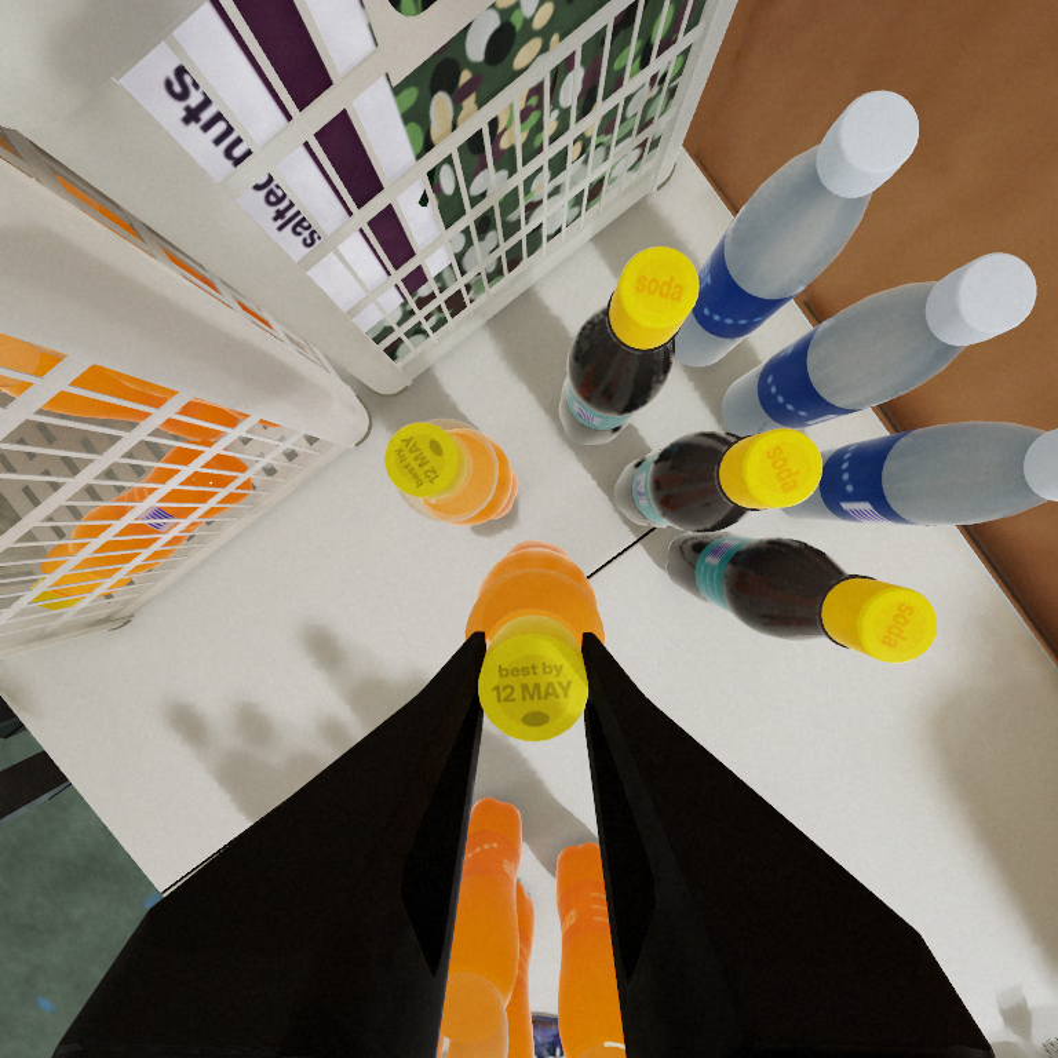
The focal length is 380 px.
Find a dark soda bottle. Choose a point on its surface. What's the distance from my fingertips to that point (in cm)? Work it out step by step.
Where the fingertips would meet: at (533, 650), depth: about 10.8 cm
Dark soda bottle: at (703, 568), depth: about 23.5 cm
Forward = object depth - fingertip depth = 23.5 - 10.8 = 12.7 cm
Right of the fingertips: about 10.8 cm
Down from the fingertips: about -1.0 cm
Total distance = sqrt(forward^2 + right^2 + down^2) = sqrt(12.7^2 + 10.8^2 + (-1.0)^2) = 16.7 cm
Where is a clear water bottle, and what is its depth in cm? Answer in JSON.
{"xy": [872, 349], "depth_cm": 17.1}
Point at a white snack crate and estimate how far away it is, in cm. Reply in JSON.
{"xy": [72, 66], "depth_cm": 8.6}
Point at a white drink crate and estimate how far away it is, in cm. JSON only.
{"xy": [132, 316], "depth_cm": 13.1}
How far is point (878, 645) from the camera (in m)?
0.132
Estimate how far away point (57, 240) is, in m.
0.111
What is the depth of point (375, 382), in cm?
28.0
